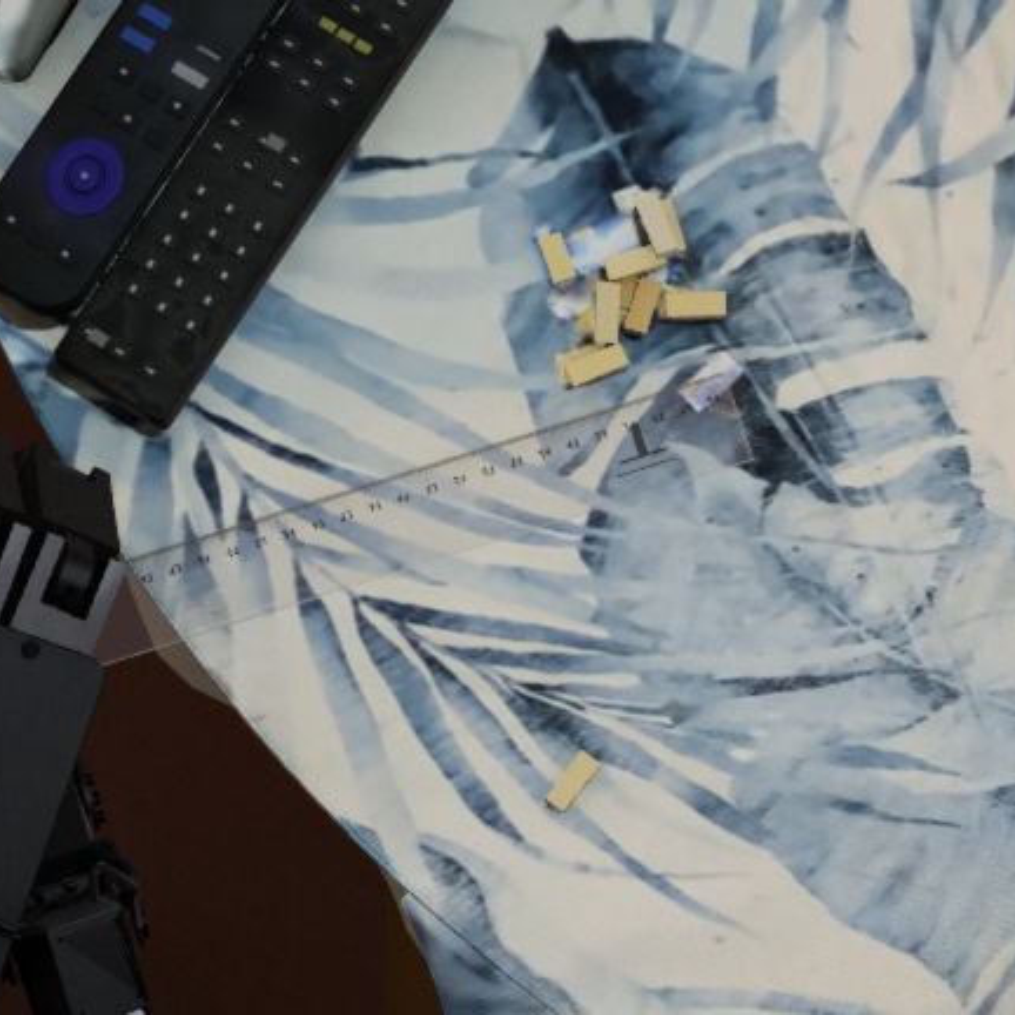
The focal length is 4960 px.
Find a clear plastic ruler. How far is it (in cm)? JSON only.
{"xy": [513, 471], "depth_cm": 153.6}
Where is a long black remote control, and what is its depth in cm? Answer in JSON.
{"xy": [200, 304], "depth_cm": 153.1}
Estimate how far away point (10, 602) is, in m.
1.401
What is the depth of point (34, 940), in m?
1.405
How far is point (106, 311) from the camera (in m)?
1.531
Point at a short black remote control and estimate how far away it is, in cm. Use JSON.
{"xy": [175, 90], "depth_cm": 154.0}
